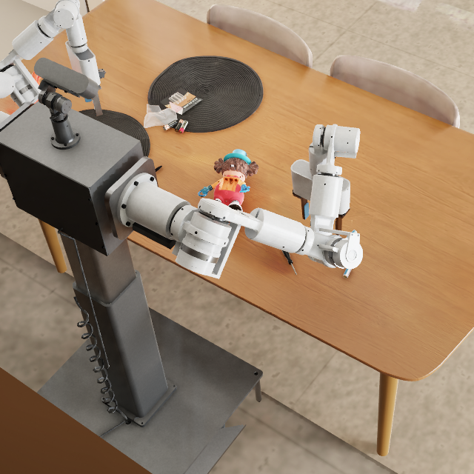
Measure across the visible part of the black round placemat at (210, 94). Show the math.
Actual size ≈ 38.9 cm
Edge pixels: (148, 94), (263, 94)
Size in pixels = 263 - 148 = 115 px
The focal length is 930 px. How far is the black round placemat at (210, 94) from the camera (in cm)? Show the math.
Depth = focal length × actual size / size in pixels = 930 × 38.9 / 115 = 314.6 cm
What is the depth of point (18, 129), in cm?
216.3
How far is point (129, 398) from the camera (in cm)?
281.7
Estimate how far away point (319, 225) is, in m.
2.23
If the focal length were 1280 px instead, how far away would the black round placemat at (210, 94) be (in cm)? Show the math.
Depth = focal length × actual size / size in pixels = 1280 × 38.9 / 115 = 433.0 cm
